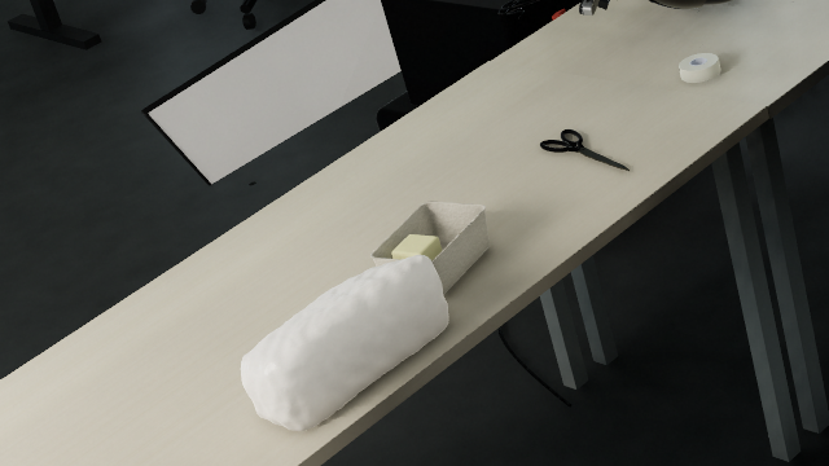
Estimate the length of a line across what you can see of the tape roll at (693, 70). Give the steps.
Real size ≈ 7.5 cm
Edge pixels: (678, 67), (719, 67)
Size in the image = 719 − 678 = 41 px
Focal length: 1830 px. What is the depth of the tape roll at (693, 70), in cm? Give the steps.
Distance from the camera = focal length × real size ÷ size in the image = 1830 × 7.5 ÷ 41 = 334.8 cm
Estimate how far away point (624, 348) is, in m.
4.031
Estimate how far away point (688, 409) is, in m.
3.772
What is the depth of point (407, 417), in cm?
402.0
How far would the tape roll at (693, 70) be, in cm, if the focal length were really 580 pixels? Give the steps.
Distance from the camera = focal length × real size ÷ size in the image = 580 × 7.5 ÷ 41 = 106.1 cm
